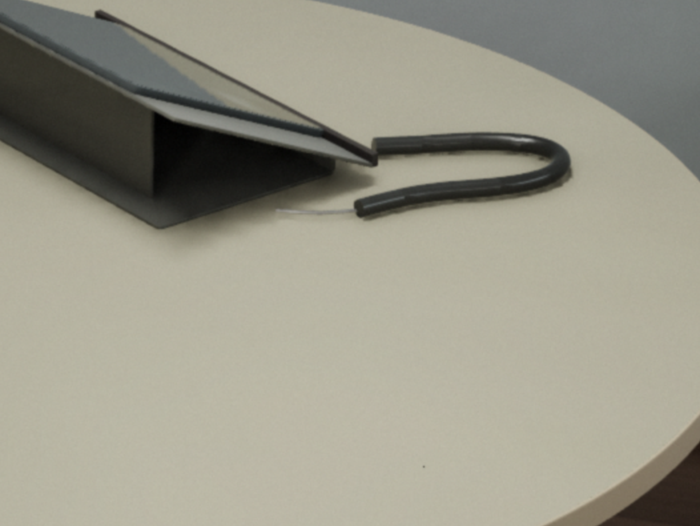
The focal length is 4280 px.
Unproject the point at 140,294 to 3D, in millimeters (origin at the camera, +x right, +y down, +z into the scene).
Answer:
(-141, 22, 2881)

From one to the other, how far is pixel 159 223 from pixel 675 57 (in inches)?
53.21

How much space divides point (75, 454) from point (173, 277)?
0.260 meters

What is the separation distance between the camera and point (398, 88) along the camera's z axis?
3206 mm

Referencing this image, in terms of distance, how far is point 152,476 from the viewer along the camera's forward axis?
2.654 metres

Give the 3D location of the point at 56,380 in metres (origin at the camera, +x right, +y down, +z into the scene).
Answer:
(-0.190, 0.076, 2.766)

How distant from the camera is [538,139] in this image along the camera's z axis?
309.6 cm

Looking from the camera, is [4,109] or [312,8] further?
[312,8]

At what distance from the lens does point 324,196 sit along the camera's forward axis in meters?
3.030

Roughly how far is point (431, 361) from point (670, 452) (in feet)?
0.604

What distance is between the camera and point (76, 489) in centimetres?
263.6

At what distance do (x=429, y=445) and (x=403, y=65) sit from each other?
60.6 centimetres

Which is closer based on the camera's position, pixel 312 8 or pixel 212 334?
pixel 212 334

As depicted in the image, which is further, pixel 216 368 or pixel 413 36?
pixel 413 36

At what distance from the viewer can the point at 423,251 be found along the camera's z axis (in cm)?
295.4

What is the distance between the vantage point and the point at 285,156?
308.1 centimetres

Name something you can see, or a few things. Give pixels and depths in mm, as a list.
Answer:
- black bent tube (490,145): 3099 mm
- tablet stand (189,167): 3060 mm

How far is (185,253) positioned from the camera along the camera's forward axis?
2.940 metres
